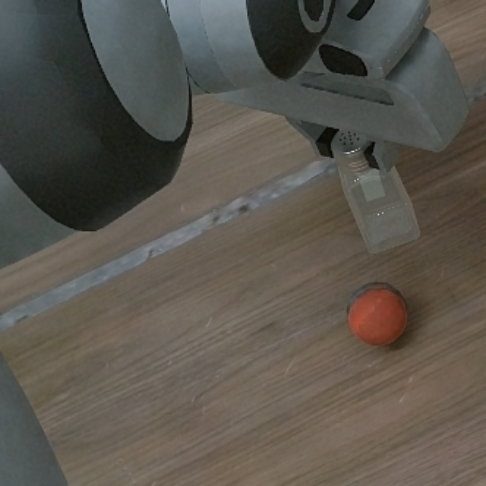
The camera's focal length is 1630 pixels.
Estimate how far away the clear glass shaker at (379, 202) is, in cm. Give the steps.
Actual size ≈ 4.4 cm
Opposite edges: (352, 214), (406, 191)
Size in pixels = √((406 − 352)² + (214 − 191)²) = 59 px
Depth = focal length × actual size / size in pixels = 1630 × 4.4 / 59 = 121.6 cm
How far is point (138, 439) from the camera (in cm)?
118.4
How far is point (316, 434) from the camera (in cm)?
114.3
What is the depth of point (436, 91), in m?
1.03
